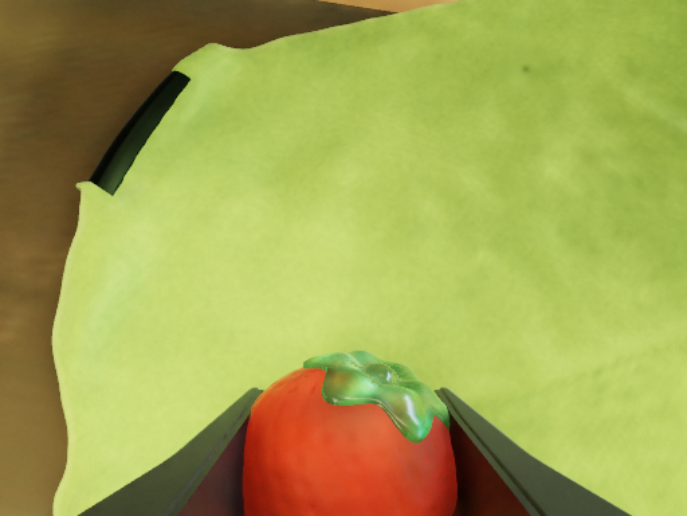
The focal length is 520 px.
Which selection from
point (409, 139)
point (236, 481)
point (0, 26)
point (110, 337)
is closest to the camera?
point (236, 481)

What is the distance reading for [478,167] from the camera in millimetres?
172

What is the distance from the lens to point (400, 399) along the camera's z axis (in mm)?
86

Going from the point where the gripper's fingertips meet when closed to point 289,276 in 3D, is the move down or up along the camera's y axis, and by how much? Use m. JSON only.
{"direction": "up", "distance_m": 0.025}

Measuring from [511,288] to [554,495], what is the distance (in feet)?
0.330

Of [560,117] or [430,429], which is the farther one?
[560,117]

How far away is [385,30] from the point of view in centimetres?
19.5

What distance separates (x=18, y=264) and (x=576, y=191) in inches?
6.98

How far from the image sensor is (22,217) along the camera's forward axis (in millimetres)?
168

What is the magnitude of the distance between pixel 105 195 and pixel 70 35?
8.1 centimetres

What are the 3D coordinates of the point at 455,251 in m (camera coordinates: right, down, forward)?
(0.034, -0.002, 0.160)

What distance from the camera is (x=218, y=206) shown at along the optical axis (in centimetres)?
16.4

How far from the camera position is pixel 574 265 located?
0.159 meters

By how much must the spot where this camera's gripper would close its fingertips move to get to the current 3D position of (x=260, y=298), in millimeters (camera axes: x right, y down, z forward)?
(-25, -19, 42)

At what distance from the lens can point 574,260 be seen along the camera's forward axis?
0.523ft

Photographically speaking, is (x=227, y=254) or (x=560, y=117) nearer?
(x=227, y=254)

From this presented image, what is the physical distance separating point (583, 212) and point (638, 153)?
32mm

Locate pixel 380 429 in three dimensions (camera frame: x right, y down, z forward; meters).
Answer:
(0.006, 0.027, 0.083)

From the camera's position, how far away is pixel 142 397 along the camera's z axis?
144 mm

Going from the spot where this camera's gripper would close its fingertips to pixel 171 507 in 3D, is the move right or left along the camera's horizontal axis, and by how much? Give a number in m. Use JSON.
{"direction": "left", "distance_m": 0.019}

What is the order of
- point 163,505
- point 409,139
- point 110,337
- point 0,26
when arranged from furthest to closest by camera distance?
point 0,26
point 409,139
point 110,337
point 163,505

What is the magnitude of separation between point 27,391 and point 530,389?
139mm

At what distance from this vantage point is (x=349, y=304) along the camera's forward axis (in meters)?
0.154

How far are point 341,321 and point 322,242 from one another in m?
0.026

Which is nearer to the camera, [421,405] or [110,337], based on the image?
[421,405]

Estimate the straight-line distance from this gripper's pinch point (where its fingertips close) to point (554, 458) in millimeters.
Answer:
65

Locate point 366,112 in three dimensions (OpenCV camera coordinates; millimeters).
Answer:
(8, -50, 181)
